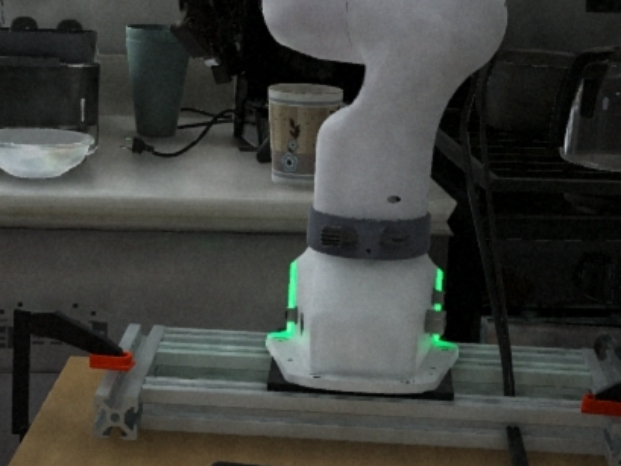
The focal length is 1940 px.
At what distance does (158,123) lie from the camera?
8.515 ft

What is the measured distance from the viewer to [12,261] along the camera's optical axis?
7.229ft

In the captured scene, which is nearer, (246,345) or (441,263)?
(246,345)

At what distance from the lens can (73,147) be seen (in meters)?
2.244

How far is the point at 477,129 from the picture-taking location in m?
2.557

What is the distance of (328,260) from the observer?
5.982ft

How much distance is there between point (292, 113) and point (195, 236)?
18.5 centimetres

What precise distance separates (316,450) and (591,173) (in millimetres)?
683

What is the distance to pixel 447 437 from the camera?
1.753 m

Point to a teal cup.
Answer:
(161, 82)

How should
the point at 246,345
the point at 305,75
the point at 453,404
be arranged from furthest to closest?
the point at 305,75 → the point at 246,345 → the point at 453,404

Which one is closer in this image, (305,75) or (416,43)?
(416,43)

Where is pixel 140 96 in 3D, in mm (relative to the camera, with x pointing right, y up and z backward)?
(-227, 183, -2589)

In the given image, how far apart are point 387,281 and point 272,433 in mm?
178

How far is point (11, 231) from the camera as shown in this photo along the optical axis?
2.196 meters

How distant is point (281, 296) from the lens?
2.251 meters

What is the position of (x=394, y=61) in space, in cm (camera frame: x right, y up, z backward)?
(7.6, 15.6, -177.2)

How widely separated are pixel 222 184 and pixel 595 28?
0.709 meters
